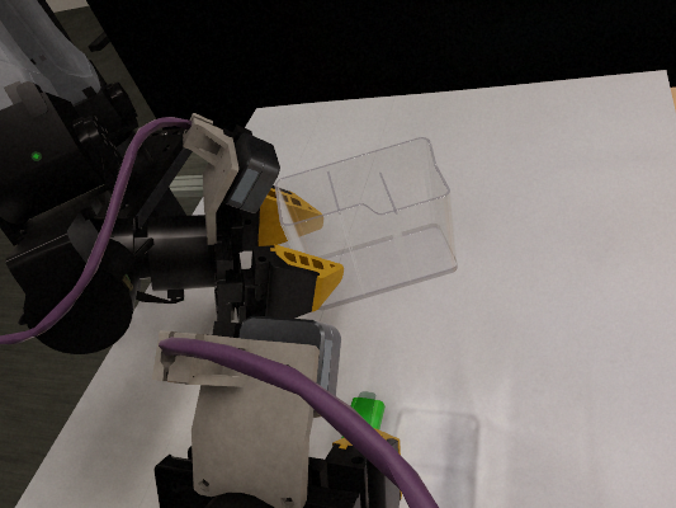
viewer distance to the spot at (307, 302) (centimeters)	39.8
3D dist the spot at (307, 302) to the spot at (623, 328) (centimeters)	23.0
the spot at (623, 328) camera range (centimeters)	37.4
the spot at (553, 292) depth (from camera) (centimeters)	41.0
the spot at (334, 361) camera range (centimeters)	23.7
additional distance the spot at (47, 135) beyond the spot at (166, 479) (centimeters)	8.9
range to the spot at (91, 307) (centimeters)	30.9
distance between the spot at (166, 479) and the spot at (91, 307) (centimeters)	11.3
